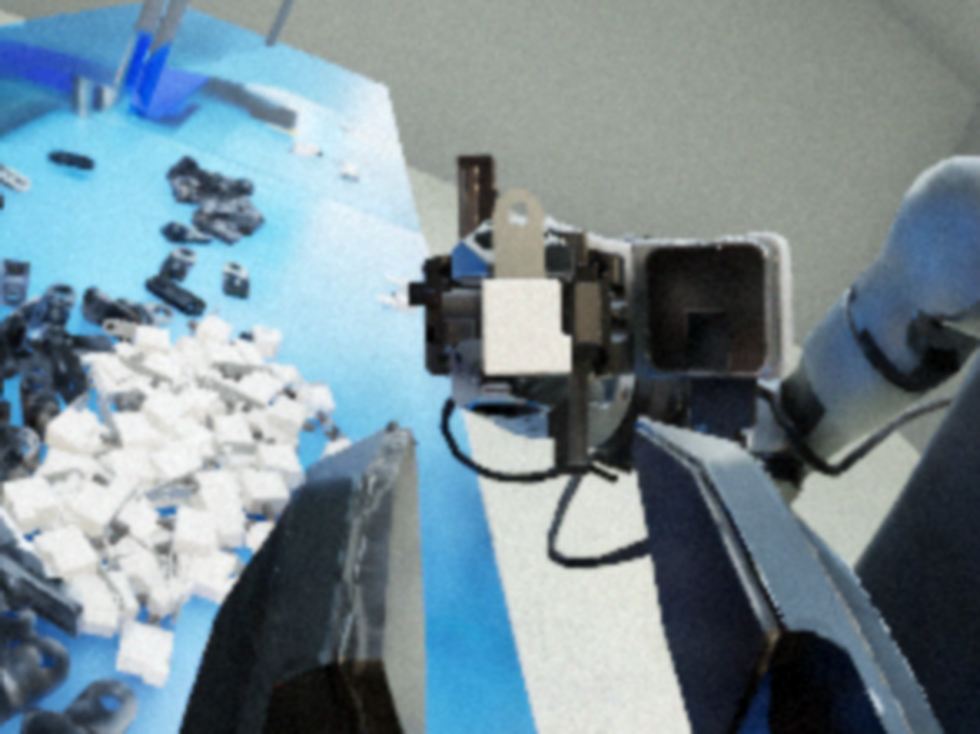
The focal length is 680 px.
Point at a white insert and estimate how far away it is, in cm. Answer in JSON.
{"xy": [526, 337], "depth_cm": 12.3}
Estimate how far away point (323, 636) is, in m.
0.05
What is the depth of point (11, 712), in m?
0.15
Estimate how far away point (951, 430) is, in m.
0.18
